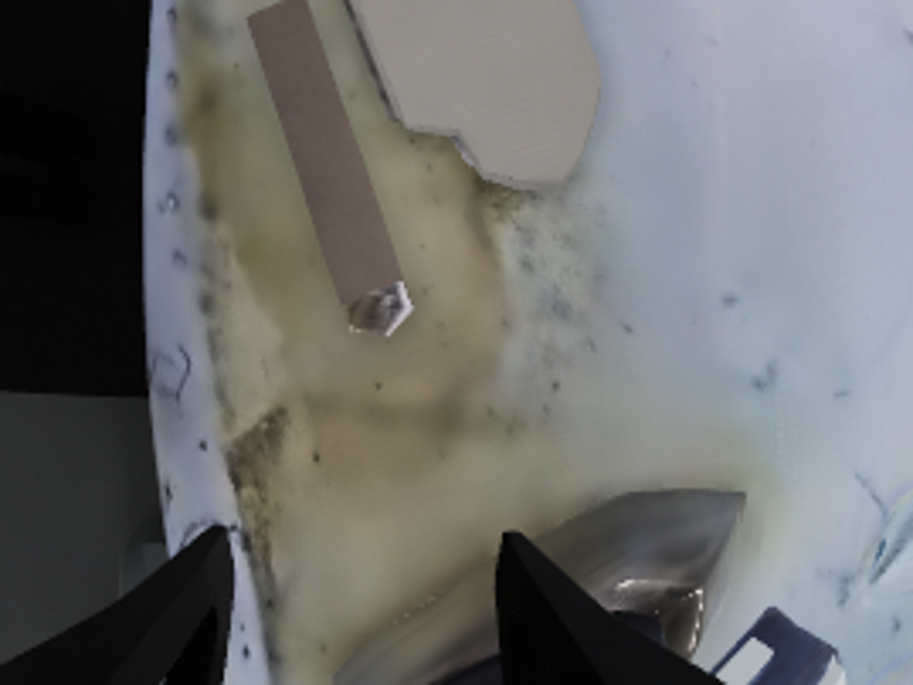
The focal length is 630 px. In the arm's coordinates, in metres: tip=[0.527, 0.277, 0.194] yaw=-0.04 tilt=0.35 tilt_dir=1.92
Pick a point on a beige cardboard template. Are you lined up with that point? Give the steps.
Beige cardboard template: pixel (439, 35)
Going straight down, the gripper lands at: (417, 408)
Error right in the image ≈ 0.007 m
Error up in the image ≈ 0.137 m
Image right, in the arm's axes = (cos(yaw), sin(yaw)) = (cos(-0.04), sin(-0.04)) = (0.999, -0.040)
Image up, in the arm's axes = (-sin(yaw), cos(yaw)) = (0.040, 0.999)
Move = error right × image right + error up × image up = 0.007 × (0.999, -0.040) + 0.137 × (0.040, 0.999) = (0.012, 0.137) m
Target = tip + move = (0.527, 0.277) + (0.012, 0.137) = (0.539, 0.414) m
Distance to move = √(0.012² + 0.137²) = 0.138 m
Lined up (within 0.02 m)? 0.138 ≥ 0.02, so no
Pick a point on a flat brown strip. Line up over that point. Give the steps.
Flat brown strip: pixel (300, 89)
Going straight down, the gripper lands at: (417, 408)
Error right in the image ≈ -0.046 m
Error up in the image ≈ 0.118 m
Image right, in the arm's axes = (cos(yaw), sin(yaw)) = (cos(-0.04), sin(-0.04)) = (0.999, -0.040)
Image up, in the arm's axes = (-sin(yaw), cos(yaw)) = (0.040, 0.999)
Move = error right × image right + error up × image up = -0.046 × (0.999, -0.040) + 0.118 × (0.040, 0.999) = (-0.041, 0.120) m
Target = tip + move = (0.527, 0.277) + (-0.041, 0.120) = (0.486, 0.397) m
Distance to move = √((-0.041)² + 0.120²) = 0.127 m
Lined up to begin with (within 0.02 m)? 0.127 ≥ 0.02, so no
